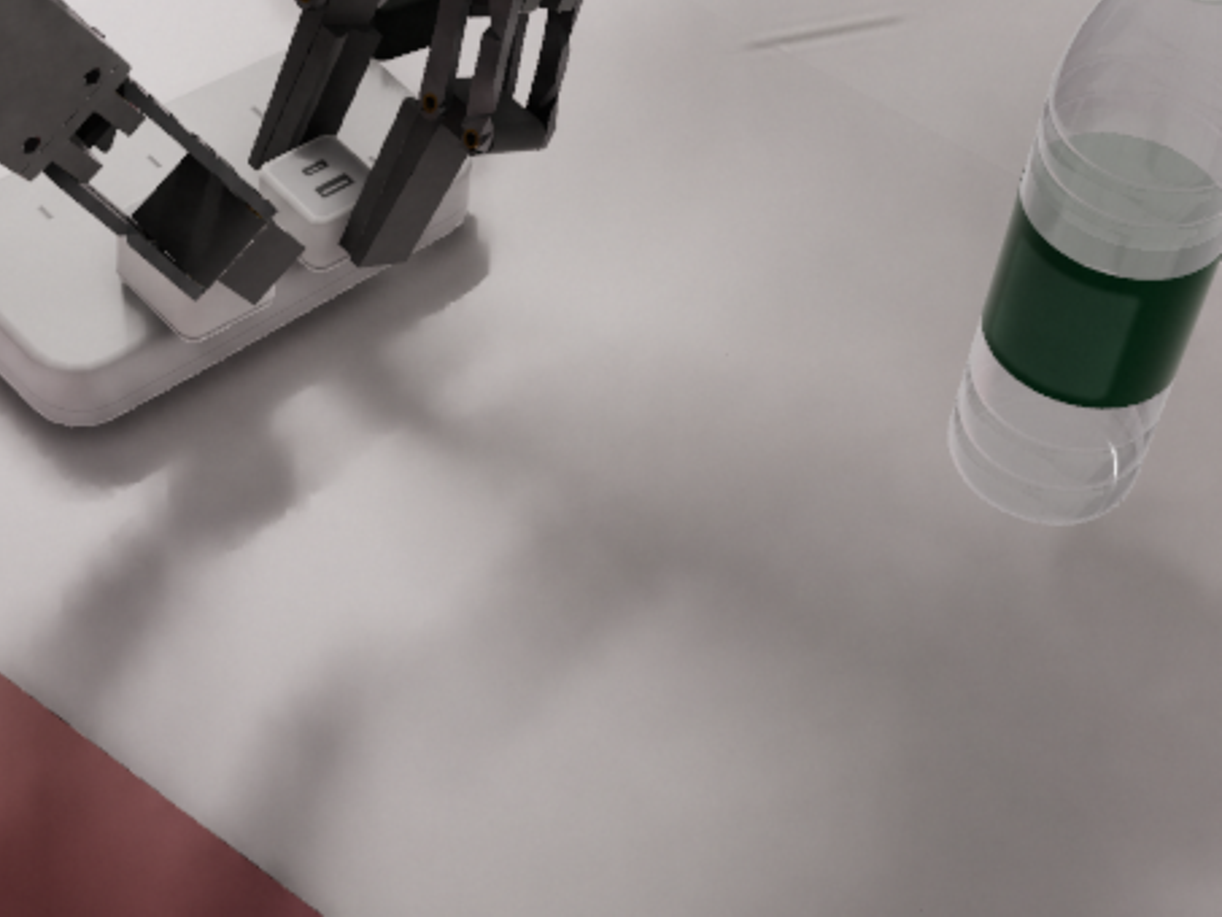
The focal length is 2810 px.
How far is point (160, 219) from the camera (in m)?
0.752
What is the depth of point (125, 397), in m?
0.880
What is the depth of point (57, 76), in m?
0.695
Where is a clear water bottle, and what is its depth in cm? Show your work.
Position in the image: (1034, 365)
Edge pixels: (1009, 218), (1213, 281)
Size in the image = sqrt((1213 - 1009)**2 + (281 - 218)**2) = 214 px
True size ~ 6.0 cm
Depth = focal length * true size / size in the image = 2810 * 6.0 / 214 = 78.8 cm
